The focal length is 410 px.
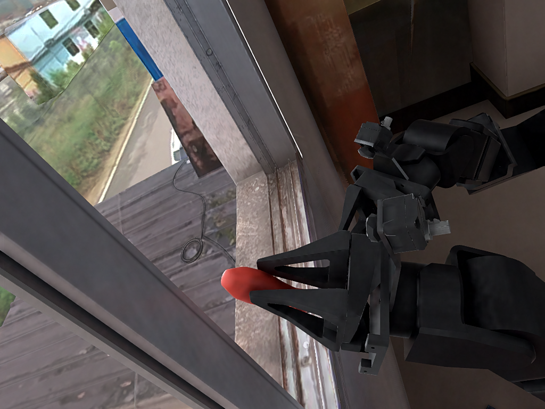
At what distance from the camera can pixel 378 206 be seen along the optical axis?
0.247 metres

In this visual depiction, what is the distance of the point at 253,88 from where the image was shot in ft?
2.248

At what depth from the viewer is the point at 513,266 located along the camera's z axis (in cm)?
29.2

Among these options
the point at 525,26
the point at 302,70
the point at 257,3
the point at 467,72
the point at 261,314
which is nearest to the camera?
the point at 261,314

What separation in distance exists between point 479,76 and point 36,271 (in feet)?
6.811

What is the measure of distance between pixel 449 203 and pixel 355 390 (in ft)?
3.998

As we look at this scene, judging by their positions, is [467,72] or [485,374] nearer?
[485,374]

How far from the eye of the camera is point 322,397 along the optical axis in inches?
18.06

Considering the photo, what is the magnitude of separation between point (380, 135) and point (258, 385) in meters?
0.260

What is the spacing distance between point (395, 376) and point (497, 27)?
1320 mm

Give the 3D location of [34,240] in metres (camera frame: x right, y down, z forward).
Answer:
(-0.105, 0.016, 0.179)

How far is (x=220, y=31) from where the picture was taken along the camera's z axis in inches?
24.34

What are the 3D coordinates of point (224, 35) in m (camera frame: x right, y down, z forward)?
(-0.074, -0.259, 0.623)

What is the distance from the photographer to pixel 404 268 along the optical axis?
298mm

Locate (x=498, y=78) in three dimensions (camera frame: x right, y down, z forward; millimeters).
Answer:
(941, -524, 1691)

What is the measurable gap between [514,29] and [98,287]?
5.725 ft

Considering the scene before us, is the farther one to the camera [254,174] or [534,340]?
[254,174]

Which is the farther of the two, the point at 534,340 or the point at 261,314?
the point at 261,314

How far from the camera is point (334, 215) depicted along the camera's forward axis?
0.990 m

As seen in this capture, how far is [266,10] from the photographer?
3.762ft

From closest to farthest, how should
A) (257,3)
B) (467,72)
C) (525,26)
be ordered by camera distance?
(257,3), (525,26), (467,72)

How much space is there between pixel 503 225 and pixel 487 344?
132.8 centimetres

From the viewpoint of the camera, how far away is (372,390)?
0.642 metres
